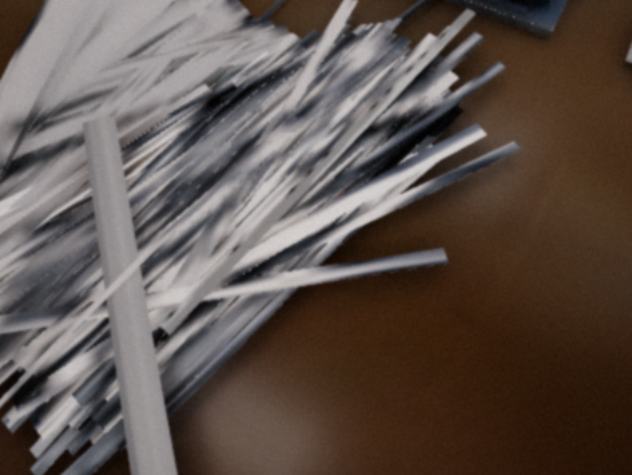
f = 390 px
In camera coordinates, the glass plate seen at 543,15 has a depth of 16.1 cm.
Judging by eye, the spot at pixel 309,230 is 11.9 cm from the camera.
The spot at pixel 255,221 is at a depth of 12.5 cm.
